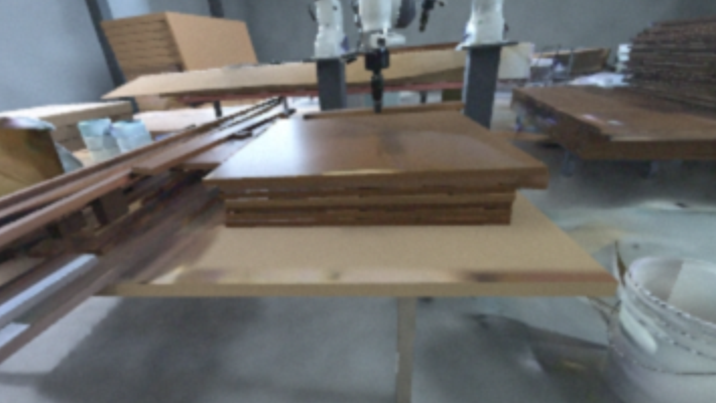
- How much distance separates the camera from the large brown board seen at <414, 154>? Measure in cm.
= 77.5
- Distance of the white bucket seen at <692, 345> from the lens? Measure in cm.
= 81.7
- Which is the far one, point <499, 222> or point <571, 232>?
= point <571, 232>
- For this image, determine the depth of point <335, 63>. Measure in cm.
= 144.6
- Distance of point <130, 250> from the lens? Measure in cm.
= 58.9
- Camera distance of point <422, 172>? Measure in cm.
= 66.5
- Which lies at a shorter distance from the camera: point <59, 260> or point <702, 275>?
= point <59, 260>
- How far are point <702, 275> and the large brown board seen at <414, 154> from each other? Measure in cm.
= 91.1
